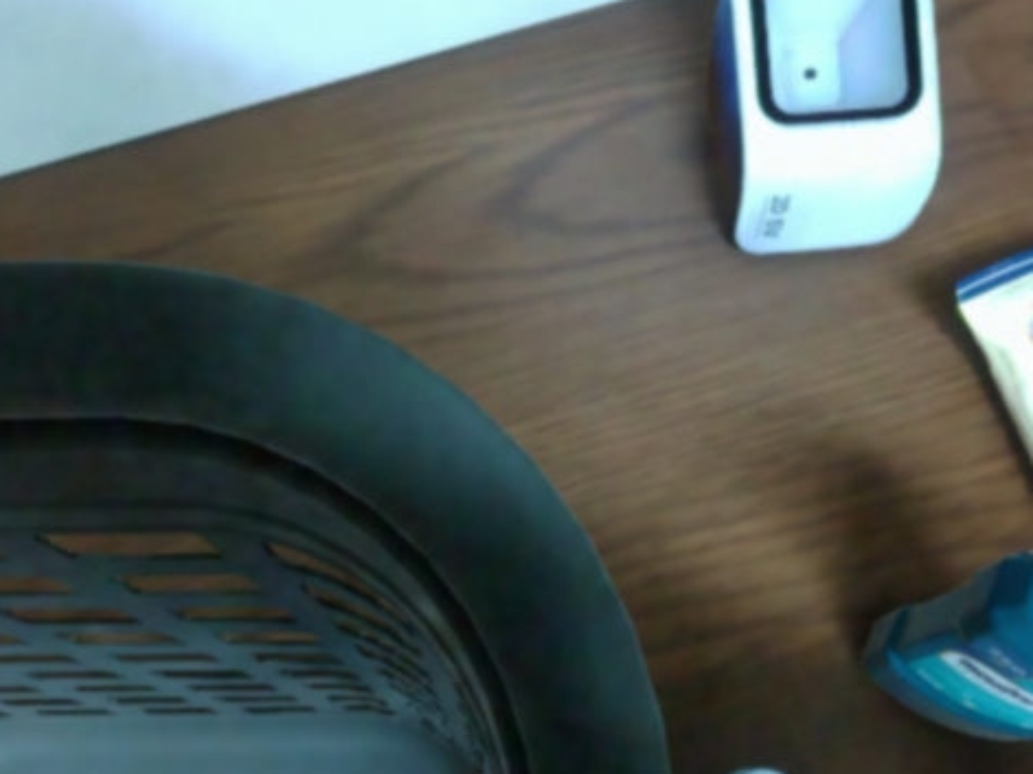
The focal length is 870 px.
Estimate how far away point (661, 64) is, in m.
0.461
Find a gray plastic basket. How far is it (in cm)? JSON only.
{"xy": [31, 373], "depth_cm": 9.9}
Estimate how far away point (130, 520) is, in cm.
12.9
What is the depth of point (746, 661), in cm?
37.3
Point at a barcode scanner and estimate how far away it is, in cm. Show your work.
Position in the image: (830, 53)
Opposite edges: (708, 117), (938, 117)
Span in pixels = 938 - 708 = 230 px
True span ≈ 10.5 cm
Distance = focal length × true span / span in pixels = 870 × 10.5 / 230 = 39.7 cm
